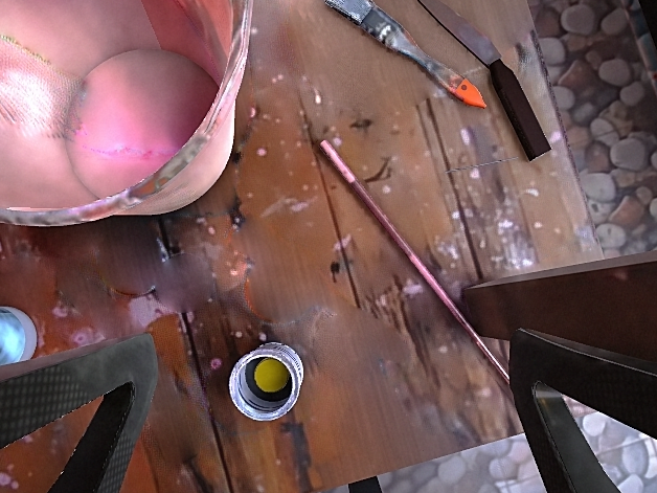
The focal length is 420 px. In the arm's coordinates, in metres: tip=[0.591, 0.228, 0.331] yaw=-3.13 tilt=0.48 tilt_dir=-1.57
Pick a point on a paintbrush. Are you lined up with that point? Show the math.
Paintbrush: pixel (398, 36)
Going straight down, the gripper lands at: (324, 319)
Gap right in the picture ≈ 0.070 m
Gap up in the picture ≈ 0.271 m
Picture right, in the arm's axes = (cos(yaw), sin(yaw)) = (cos(-3.13), sin(-3.13)) = (-1.000, -0.012)
Picture up, in the arm's axes = (-sin(yaw), cos(yaw)) = (0.012, -1.000)
Move = gap right × picture right + gap up × picture up = 0.070 × (-1.000, -0.012) + 0.271 × (0.012, -1.000) = (-0.067, -0.272) m
New position = tip + move = (0.591, 0.228) + (-0.067, -0.272) = (0.524, -0.044) m
Distance to move = √((-0.067)² + (-0.272)²) = 0.280 m
Lined up (within 0.02 m)? 0.280 ≥ 0.02, so no
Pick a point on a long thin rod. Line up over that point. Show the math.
Long thin rod: pixel (363, 196)
Going straight down, the gripper lands at: (324, 319)
Gap right in the picture ≈ 0.036 m
Gap up in the picture ≈ 0.115 m
Picture right, in the arm's axes = (cos(yaw), sin(yaw)) = (cos(-3.13), sin(-3.13)) = (-1.000, -0.012)
Picture up, in the arm's axes = (-sin(yaw), cos(yaw)) = (0.012, -1.000)
Move = gap right × picture right + gap up × picture up = 0.036 × (-1.000, -0.012) + 0.115 × (0.012, -1.000) = (-0.035, -0.115) m
New position = tip + move = (0.591, 0.228) + (-0.035, -0.115) = (0.556, 0.113) m
Distance to move = √((-0.035)² + (-0.115)²) = 0.120 m
Lined up before the move (within 0.02 m)? 0.120 ≥ 0.02, so no
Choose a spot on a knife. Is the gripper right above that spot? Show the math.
Knife: pixel (529, 141)
Going straight down, the gripper lands at: (324, 319)
Gap right in the picture ≈ 0.193 m
Gap up in the picture ≈ 0.167 m
Picture right, in the arm's axes = (cos(yaw), sin(yaw)) = (cos(-3.13), sin(-3.13)) = (-1.000, -0.012)
Picture up, in the arm's axes = (-sin(yaw), cos(yaw)) = (0.012, -1.000)
Move = gap right × picture right + gap up × picture up = 0.193 × (-1.000, -0.012) + 0.167 × (0.012, -1.000) = (-0.191, -0.169) m
New position = tip + move = (0.591, 0.228) + (-0.191, -0.169) = (0.400, 0.059) m
Distance to move = √((-0.191)² + (-0.169)²) = 0.255 m
Lined up (within 0.02 m)? 0.255 ≥ 0.02, so no
